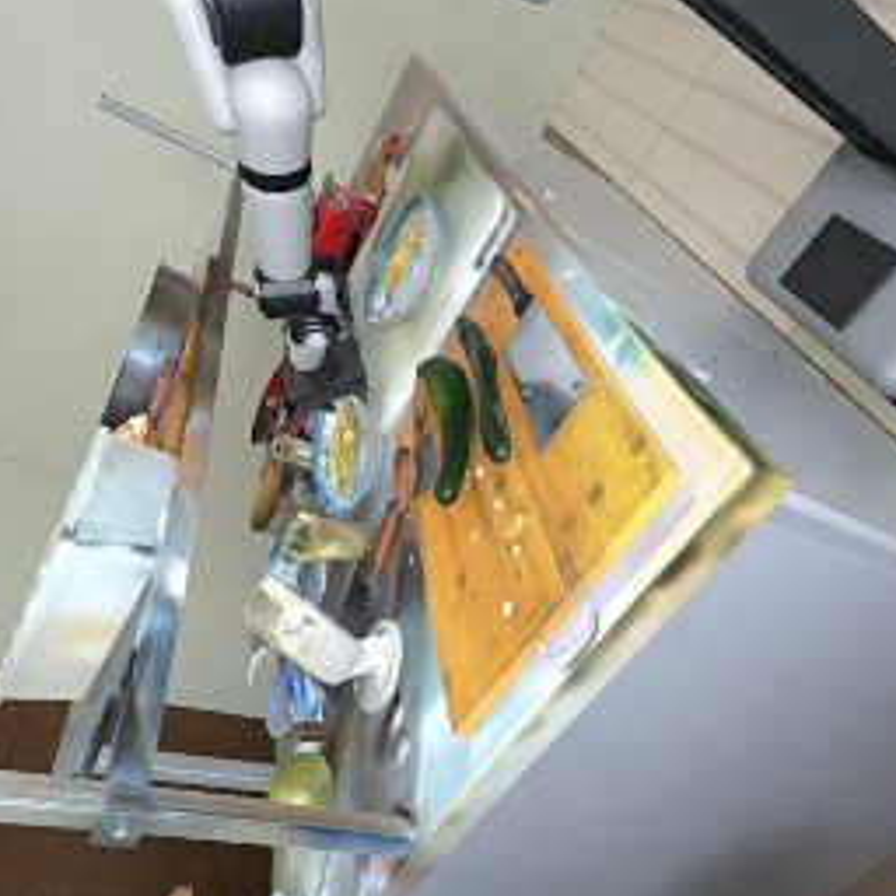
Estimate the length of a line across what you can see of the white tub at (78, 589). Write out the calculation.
Real size: about 31.4 cm
Edges: (42, 699), (146, 447)
Apparent size = sqrt((146 - 42)^2 + (699 - 447)^2) = 273 px
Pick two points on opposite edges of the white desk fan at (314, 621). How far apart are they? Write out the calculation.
Real size: about 19.3 cm
Edges: (259, 583), (394, 676)
Apparent size = sqrt((394 - 259)^2 + (676 - 583)^2) = 164 px
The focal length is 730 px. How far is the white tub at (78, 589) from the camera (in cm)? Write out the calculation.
Depth = focal length * real size / apparent size = 730 * 31.4 / 273 = 84.0 cm
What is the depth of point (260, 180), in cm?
63.0
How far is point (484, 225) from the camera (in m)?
1.038
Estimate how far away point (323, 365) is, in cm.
88.1
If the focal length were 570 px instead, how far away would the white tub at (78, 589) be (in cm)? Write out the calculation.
Depth = focal length * real size / apparent size = 570 * 31.4 / 273 = 65.6 cm
